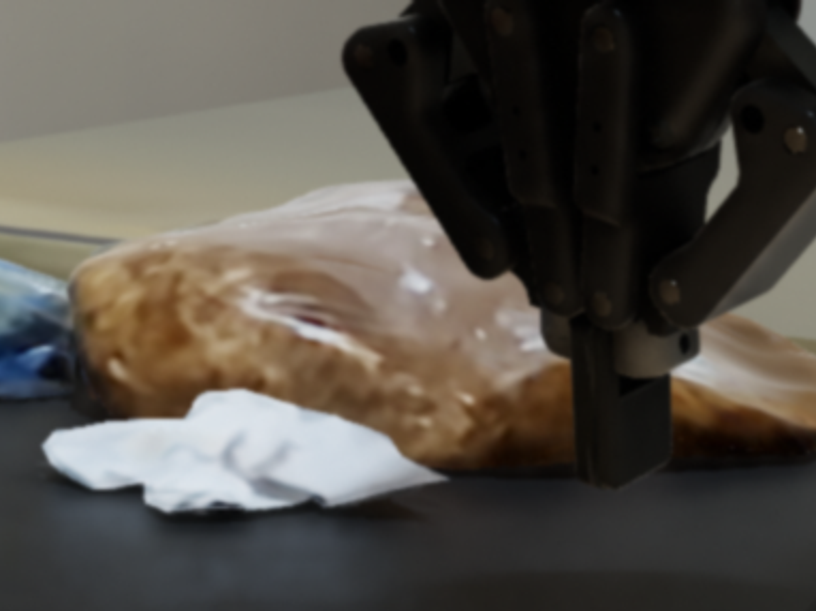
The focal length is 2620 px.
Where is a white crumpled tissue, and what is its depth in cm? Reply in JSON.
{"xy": [229, 462], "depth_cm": 75.1}
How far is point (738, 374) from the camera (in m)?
0.895
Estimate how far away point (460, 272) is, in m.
0.809
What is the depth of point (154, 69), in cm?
167.9
